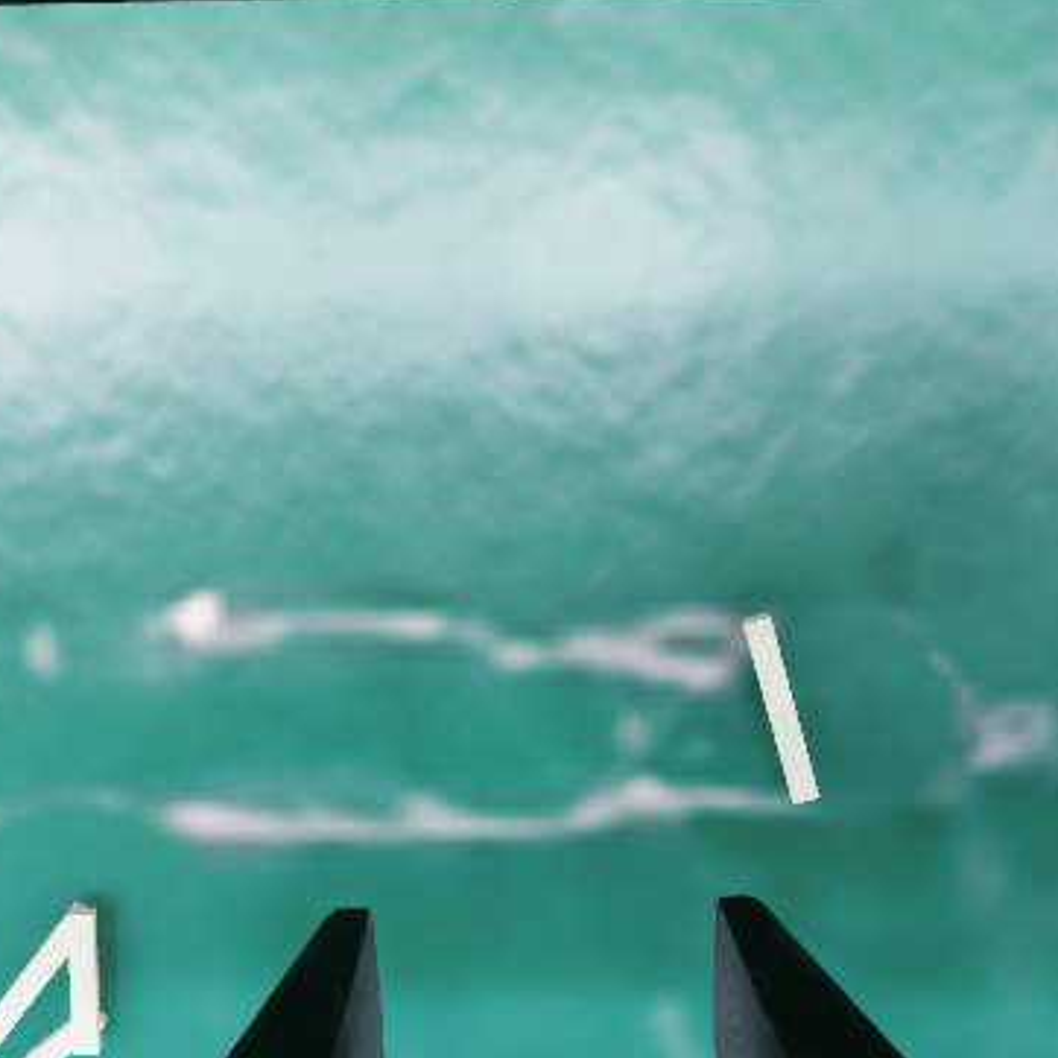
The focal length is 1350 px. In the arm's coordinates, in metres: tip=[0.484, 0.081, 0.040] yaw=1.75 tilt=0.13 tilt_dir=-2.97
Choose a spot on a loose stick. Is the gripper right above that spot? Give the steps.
Loose stick: at (767, 661)
Spot straight below the gripper: (528, 695)
Error right in the picture ≈ 0.025 m
Error up in the picture ≈ 0.005 m
Picture right, in the arm's axes = (cos(yaw), sin(yaw)) = (cos(1.75), sin(1.75)) = (-0.178, 0.984)
Picture up, in the arm's axes = (-sin(yaw), cos(yaw)) = (-0.984, -0.178)
Move = error right × picture right + error up × picture up = 0.025 × (-0.178, 0.984) + 0.005 × (-0.984, -0.178) = (-0.009, 0.024) m
Target = tip + move = (0.484, 0.081) + (-0.009, 0.024) = (0.475, 0.105) m
Distance to move = √((-0.009)² + 0.024²) = 0.026 m
Lined up (within 0.02 m)? 0.026 ≥ 0.02, so no
